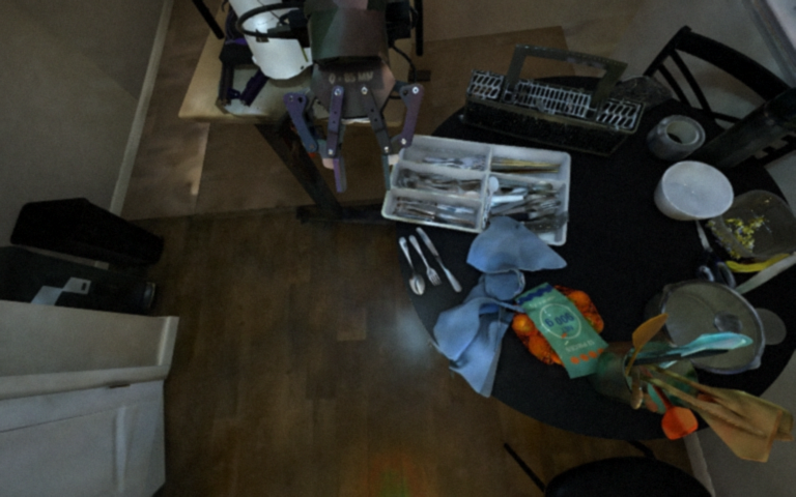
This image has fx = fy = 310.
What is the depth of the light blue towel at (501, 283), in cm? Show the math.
Actual span ≈ 42.0 cm
Opposite edges: (449, 372), (532, 232)
Apparent span = √((532 − 449)² + (372 − 232)²) = 163 px
Depth = focal length × actual span / apparent span = 310 × 42.0 / 163 = 79.9 cm
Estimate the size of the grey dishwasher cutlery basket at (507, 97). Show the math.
Actual span ≈ 45.6 cm
Opposite edges: (470, 76), (641, 115)
Apparent span = √((641 − 470)² + (115 − 76)²) = 175 px
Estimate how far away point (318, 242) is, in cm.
171.3
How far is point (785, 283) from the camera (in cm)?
76.6
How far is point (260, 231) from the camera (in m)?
1.769
